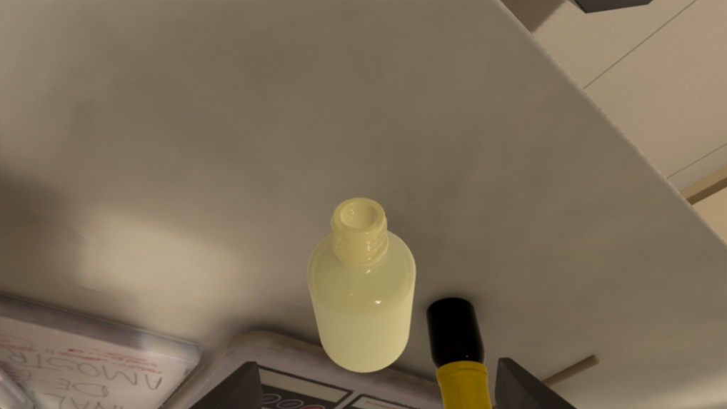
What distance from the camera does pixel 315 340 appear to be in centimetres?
22.1

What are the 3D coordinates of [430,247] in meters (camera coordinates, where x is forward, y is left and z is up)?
(0.162, -0.029, -0.018)

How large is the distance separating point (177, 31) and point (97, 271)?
0.425ft

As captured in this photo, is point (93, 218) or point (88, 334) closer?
point (93, 218)

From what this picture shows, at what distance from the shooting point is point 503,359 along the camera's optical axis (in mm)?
97

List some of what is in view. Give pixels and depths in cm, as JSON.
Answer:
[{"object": "black bottle", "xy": [453, 350], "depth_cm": 16.8}, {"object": "pale yellow dropper bottle", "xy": [363, 327], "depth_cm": 12.9}, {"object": "long thin brown rod", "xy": [583, 365], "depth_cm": 23.2}]

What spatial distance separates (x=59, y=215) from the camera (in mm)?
149

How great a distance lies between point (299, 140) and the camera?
125 millimetres

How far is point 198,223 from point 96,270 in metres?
0.065

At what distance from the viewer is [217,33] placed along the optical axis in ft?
0.332

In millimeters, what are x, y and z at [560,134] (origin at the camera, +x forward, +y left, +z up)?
(123, -64, 23)

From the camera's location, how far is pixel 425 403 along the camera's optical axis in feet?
0.810

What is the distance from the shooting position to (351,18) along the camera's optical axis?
98 mm

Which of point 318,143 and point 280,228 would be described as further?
point 280,228

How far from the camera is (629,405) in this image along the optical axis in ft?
0.961

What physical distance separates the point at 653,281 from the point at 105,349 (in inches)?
11.19

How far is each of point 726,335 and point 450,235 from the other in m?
0.192

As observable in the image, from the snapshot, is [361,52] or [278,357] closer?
[361,52]
